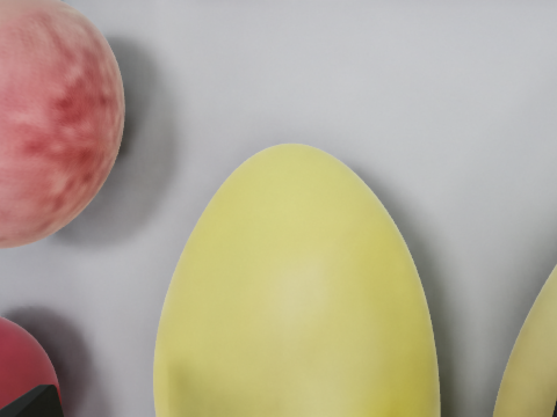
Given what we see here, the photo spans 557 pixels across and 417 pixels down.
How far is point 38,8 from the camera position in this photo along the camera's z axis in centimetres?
15.3

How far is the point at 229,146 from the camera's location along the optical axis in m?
0.188

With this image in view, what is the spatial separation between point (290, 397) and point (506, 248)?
0.078m

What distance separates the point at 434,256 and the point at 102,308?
0.121 metres

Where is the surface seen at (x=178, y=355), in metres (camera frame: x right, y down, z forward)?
(-0.024, 0.036, 0.138)

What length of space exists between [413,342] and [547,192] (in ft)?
0.211

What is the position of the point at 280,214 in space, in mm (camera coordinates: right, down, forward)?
(0, 1, 126)

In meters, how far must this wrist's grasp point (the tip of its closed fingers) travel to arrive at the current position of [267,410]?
0.019

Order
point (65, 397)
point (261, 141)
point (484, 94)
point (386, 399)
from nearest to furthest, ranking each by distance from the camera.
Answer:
point (386, 399) → point (484, 94) → point (261, 141) → point (65, 397)

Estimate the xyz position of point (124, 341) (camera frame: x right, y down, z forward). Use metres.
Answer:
(-0.055, 0.048, 0.206)

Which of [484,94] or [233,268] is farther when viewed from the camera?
[484,94]

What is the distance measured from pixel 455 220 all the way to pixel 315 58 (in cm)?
6.6

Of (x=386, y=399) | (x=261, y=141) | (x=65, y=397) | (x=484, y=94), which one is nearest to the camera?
(x=386, y=399)

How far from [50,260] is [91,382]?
1.91 inches

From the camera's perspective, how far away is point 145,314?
0.203 meters

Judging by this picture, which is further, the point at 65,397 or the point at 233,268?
the point at 65,397

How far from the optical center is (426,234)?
0.166m

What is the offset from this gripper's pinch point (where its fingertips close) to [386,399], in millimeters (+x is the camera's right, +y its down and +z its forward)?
(17, 3, 13)

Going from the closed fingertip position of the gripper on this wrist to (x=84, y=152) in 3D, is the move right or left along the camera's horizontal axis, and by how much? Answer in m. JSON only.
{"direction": "left", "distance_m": 0.059}

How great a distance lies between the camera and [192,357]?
134mm

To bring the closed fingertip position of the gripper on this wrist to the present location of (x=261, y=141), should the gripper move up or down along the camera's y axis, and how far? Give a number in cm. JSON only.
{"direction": "up", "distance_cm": 5.9}

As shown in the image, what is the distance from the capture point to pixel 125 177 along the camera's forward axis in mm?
204

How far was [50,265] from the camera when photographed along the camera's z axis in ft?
0.714

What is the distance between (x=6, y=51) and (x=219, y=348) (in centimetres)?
9.1

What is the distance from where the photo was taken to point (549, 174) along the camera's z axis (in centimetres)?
15.3

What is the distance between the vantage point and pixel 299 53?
17.8cm

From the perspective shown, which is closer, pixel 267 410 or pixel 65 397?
pixel 267 410
